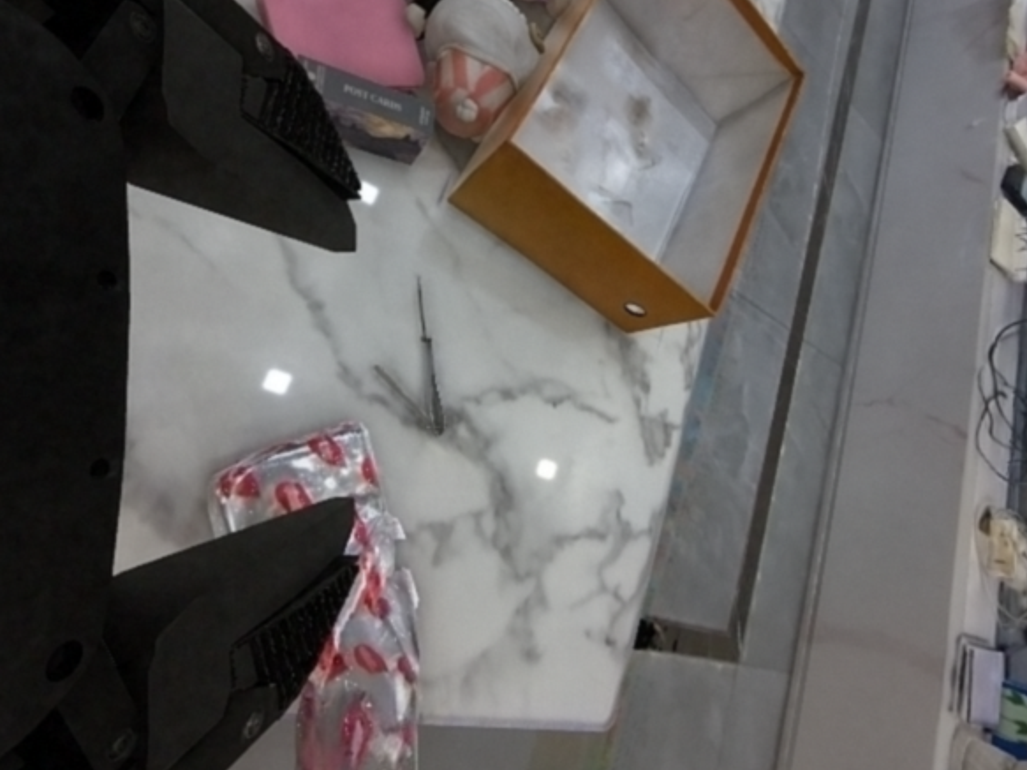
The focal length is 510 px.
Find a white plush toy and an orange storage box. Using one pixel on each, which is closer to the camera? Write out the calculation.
White plush toy: at (497, 43), depth ≈ 38.5 cm
Orange storage box: at (670, 148), depth ≈ 55.4 cm
Depths: 38.5 < 55.4
Closer: white plush toy
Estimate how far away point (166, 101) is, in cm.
9.0
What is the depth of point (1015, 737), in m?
1.037
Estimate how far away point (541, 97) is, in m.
0.469
